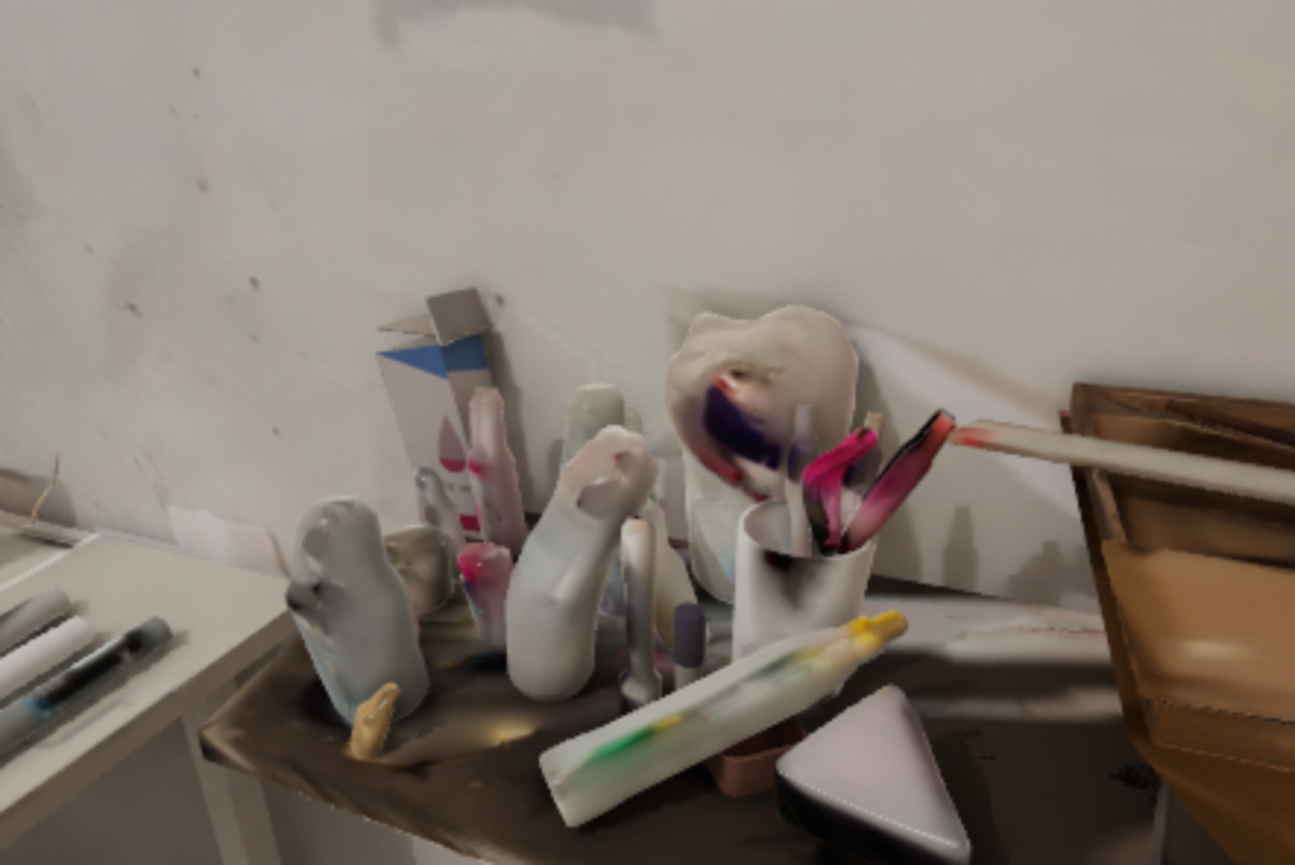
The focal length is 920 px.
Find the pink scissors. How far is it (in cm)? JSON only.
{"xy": [818, 491], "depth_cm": 42.6}
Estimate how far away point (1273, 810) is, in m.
0.243
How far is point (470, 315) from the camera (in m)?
0.602
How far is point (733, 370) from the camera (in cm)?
46.6
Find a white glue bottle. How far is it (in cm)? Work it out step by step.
Position in the image: (634, 740)
Endpoints: (551, 794), (905, 617)
Span in pixels = √((905 − 551)² + (794 − 617)²) = 396 px
Actual span ≈ 17.4 cm
Distance from the camera = focal length × actual span / span in pixels = 920 × 17.4 / 396 = 40.4 cm
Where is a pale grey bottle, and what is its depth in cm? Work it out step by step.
Position in the image: (335, 579)
Endpoints: (302, 632), (406, 591)
Span in pixels = √((406 − 302)² + (632 − 591)²) = 112 px
Actual span ≈ 5.3 cm
Distance from the camera = focal length × actual span / span in pixels = 920 × 5.3 / 112 = 43.5 cm
